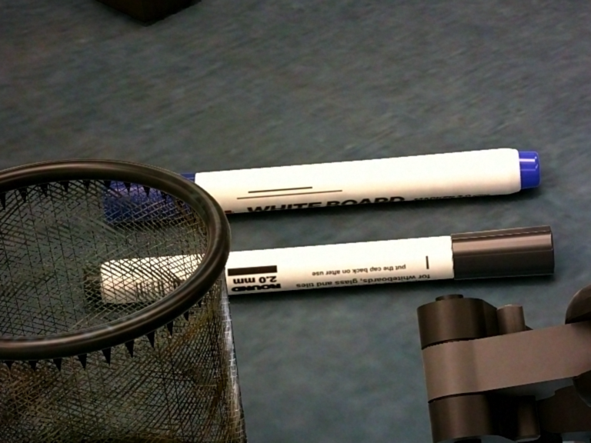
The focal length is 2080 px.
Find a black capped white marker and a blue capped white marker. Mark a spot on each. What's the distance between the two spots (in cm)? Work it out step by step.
Black capped white marker: at (384, 270), depth ~ 66.4 cm
Blue capped white marker: at (515, 174), depth ~ 70.3 cm
Gap across the image ~ 5.6 cm
Depth gap = 70.3 - 66.4 = 3.9 cm
Distance = sqrt(gap across the image**2 + depth gap**2) = sqrt(5.6**2 + 3.9**2) = 6.8 cm
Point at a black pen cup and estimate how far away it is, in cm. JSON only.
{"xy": [208, 271], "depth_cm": 50.4}
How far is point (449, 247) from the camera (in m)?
0.663
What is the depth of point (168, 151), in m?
0.760
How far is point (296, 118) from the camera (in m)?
0.771
